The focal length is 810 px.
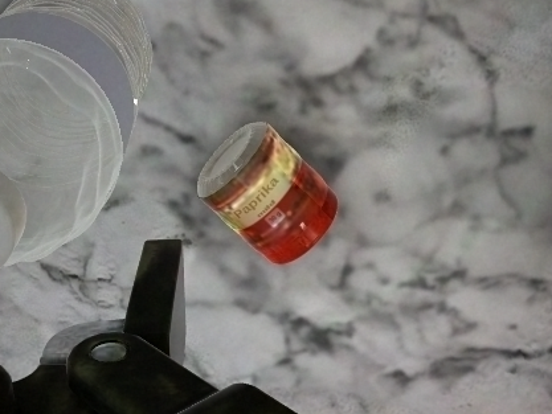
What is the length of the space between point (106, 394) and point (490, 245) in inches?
13.46

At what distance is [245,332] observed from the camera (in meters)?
0.426

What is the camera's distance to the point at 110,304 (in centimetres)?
41.4

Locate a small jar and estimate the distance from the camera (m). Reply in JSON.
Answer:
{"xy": [244, 195], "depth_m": 0.346}

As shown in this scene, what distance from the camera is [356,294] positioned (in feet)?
1.384

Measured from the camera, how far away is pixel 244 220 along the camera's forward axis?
0.354 m

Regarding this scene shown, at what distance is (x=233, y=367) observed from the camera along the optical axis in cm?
43.4

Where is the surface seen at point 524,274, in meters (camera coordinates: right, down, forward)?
(0.129, 0.035, 0.425)

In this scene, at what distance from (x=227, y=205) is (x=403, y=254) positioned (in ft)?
0.360

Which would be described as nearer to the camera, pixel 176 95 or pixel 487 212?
pixel 176 95

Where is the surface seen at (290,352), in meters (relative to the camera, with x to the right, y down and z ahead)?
(0.008, 0.078, 0.433)

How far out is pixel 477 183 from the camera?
0.402 m

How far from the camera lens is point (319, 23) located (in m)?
0.364

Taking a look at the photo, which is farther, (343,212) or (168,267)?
(343,212)

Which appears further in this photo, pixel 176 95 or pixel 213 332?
pixel 213 332

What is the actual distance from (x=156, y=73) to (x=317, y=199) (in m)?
0.093

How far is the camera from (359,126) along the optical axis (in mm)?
385

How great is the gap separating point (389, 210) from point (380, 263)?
0.030 metres
